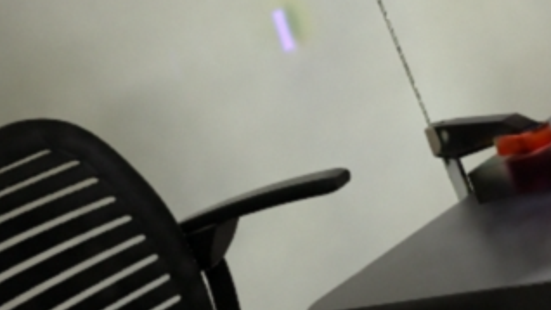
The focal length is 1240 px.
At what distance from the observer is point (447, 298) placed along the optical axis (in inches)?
22.61

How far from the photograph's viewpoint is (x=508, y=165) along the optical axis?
71.0 cm

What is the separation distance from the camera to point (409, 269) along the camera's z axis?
65.2cm

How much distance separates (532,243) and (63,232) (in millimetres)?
792

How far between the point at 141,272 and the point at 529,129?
27.92 inches

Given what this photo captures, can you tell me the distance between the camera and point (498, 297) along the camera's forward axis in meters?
0.553

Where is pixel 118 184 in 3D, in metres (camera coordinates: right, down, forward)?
(-0.168, 0.032, 1.356)

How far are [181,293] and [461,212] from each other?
667 mm

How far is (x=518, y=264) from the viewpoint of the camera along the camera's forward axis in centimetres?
57.4

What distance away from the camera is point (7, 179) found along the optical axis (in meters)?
1.304

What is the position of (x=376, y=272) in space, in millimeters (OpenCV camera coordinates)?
(55, 64, 675)

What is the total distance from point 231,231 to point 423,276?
0.768 meters

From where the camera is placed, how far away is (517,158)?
0.709 meters

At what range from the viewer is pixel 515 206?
2.256 feet

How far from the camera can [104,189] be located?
134.9 centimetres

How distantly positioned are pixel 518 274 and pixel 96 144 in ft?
2.819

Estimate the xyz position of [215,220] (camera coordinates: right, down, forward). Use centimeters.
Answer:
(-6.5, 7.2, 136.2)
